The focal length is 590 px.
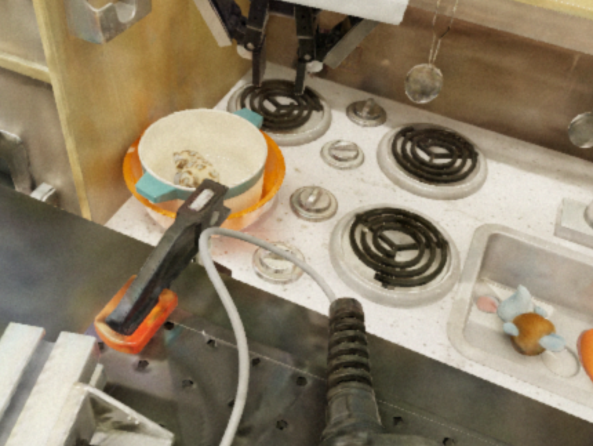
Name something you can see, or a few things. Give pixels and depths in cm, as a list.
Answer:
- hanging utensil [419, 90]: 70.6 cm
- small round hanging disc [581, 127]: 66.2 cm
- hob knob [337, 148]: 69.8 cm

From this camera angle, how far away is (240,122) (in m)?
0.61

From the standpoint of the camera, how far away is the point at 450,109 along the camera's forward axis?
2.566ft

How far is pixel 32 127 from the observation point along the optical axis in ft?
1.73

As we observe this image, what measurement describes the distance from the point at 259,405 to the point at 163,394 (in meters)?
0.05

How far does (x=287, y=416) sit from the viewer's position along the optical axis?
0.931 feet

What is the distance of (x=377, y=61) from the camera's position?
778 mm

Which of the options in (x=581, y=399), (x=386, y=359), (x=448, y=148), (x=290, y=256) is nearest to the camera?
(x=386, y=359)

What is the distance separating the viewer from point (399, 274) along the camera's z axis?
570 mm

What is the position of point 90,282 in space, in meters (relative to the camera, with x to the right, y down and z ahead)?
(-0.119, 0.034, 0.340)

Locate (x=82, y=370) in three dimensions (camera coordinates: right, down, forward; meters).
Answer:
(-0.090, 0.062, 0.248)

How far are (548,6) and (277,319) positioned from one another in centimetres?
37.0

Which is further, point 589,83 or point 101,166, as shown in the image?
point 589,83

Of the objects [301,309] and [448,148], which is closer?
[301,309]

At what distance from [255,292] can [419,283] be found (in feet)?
0.86

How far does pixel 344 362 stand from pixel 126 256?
153mm

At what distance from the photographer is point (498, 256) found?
662 mm

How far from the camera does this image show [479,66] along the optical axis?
0.73 m
